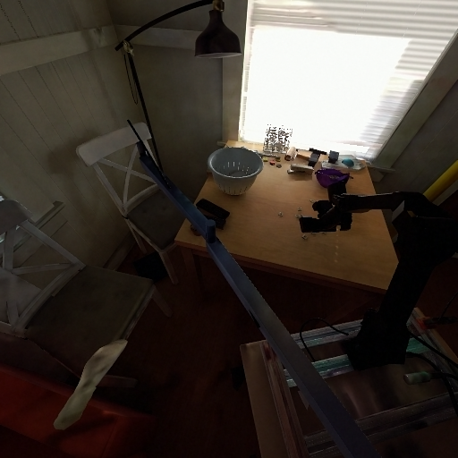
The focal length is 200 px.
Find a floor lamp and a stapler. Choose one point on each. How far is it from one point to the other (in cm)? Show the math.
Floor lamp: at (225, 39), depth ~ 77.7 cm
Stapler: at (300, 170), depth ~ 111.2 cm
Offset across the image ~ 58.6 cm
Depth offset = 111.2 - 77.7 = 33.5 cm
Straight-line distance = sqrt(offset across the image**2 + depth offset**2) = sqrt(58.6**2 + 33.5**2) = 67.5 cm
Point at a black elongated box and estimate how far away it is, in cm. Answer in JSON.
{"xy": [211, 208], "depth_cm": 90.8}
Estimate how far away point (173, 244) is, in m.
1.162
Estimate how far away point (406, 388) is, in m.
0.530
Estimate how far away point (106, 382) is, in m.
0.829
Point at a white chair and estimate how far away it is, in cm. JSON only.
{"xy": [105, 315], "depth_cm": 85.6}
